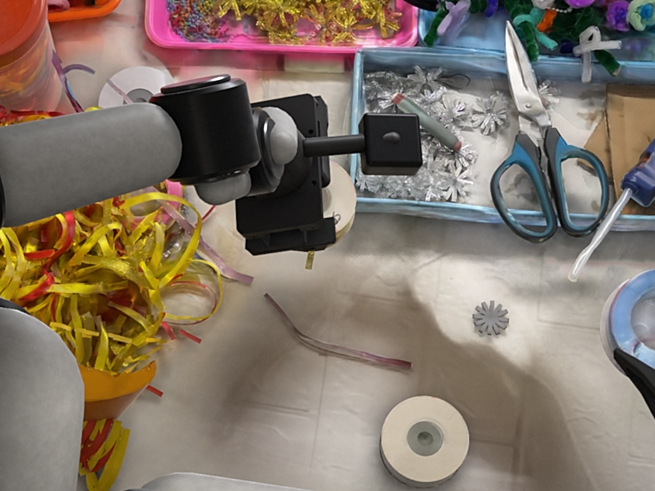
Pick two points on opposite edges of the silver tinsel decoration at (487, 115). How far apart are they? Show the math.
True size ≈ 2.7 cm
Endpoints: (476, 120), (505, 108)
Size in the image = √((505 - 476)² + (120 - 108)²) = 31 px
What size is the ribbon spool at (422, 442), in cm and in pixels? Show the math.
True size ≈ 7.3 cm
Endpoints: (402, 483), (444, 400)
Size in the image = √((444 - 402)² + (483 - 400)²) = 93 px
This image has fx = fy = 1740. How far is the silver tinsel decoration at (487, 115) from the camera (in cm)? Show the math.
Distance from the camera = focal length · true size / size in the image = 1740 · 2.7 / 31 = 151.5 cm
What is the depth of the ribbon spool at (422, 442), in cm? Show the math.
Distance from the camera = focal length · true size / size in the image = 1740 · 7.3 / 93 = 136.6 cm
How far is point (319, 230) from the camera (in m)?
1.287
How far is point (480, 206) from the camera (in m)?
1.451
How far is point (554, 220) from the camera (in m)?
1.407
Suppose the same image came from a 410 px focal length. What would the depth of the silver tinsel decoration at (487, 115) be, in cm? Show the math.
Distance from the camera = focal length · true size / size in the image = 410 · 2.7 / 31 = 35.7 cm
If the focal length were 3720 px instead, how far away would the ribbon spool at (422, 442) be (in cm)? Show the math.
Distance from the camera = focal length · true size / size in the image = 3720 · 7.3 / 93 = 292.0 cm
